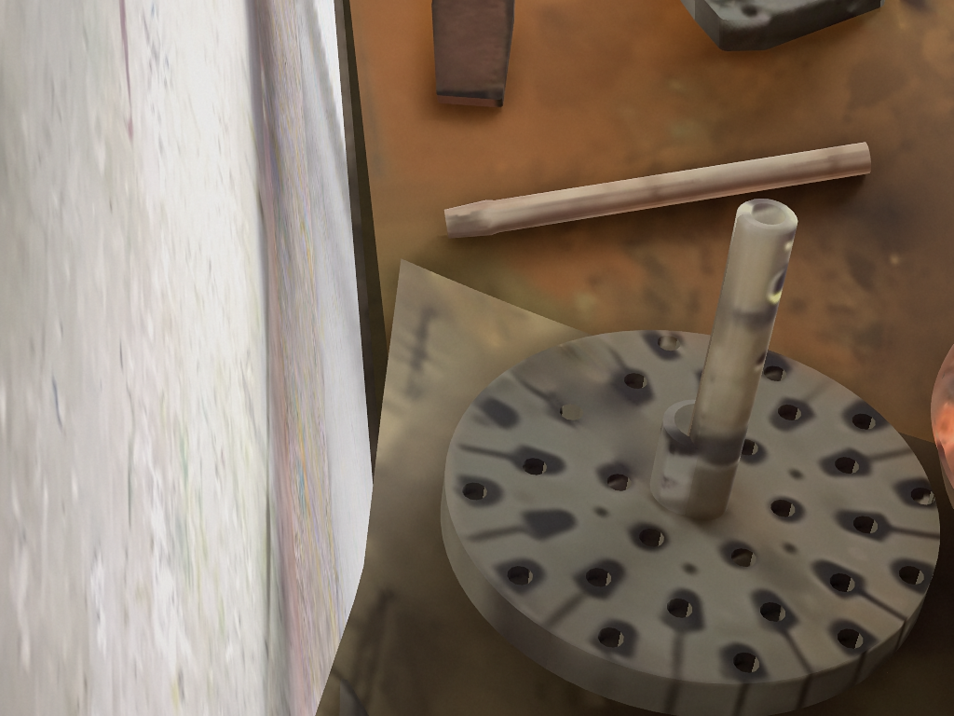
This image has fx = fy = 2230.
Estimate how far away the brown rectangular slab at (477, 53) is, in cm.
74.3
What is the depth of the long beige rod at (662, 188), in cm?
70.5
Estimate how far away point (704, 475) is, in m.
0.593
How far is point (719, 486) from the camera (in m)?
0.595
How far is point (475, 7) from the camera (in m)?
0.760
